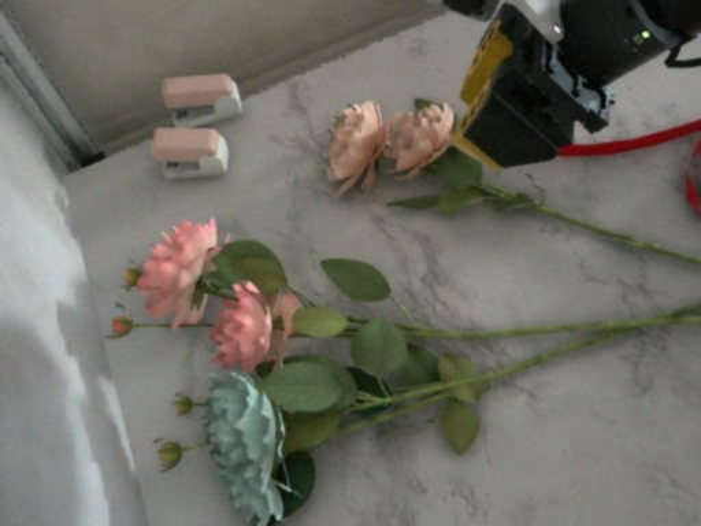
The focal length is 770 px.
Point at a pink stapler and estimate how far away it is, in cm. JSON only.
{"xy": [212, 95], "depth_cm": 69.1}
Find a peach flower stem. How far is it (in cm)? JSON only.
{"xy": [347, 147], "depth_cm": 60.8}
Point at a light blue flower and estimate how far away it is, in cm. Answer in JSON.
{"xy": [270, 444], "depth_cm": 47.0}
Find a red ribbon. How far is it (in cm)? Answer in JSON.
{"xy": [666, 134], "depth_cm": 60.7}
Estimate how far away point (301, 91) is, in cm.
72.0
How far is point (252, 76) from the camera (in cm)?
79.1
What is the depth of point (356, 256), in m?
0.61
